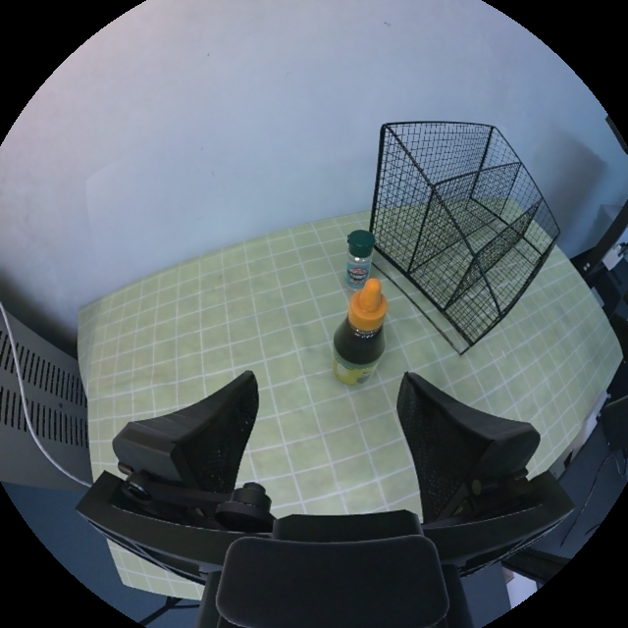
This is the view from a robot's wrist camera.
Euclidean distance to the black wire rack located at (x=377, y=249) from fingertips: 0.30 m
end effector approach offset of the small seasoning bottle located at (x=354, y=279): 0.26 m
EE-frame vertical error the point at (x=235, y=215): 0.12 m up
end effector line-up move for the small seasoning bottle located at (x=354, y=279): 0.04 m to the right; 0.02 m up
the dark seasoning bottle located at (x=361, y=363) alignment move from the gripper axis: 0.04 m to the right; 0.04 m down
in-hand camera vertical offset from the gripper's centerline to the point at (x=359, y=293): 0.03 m up
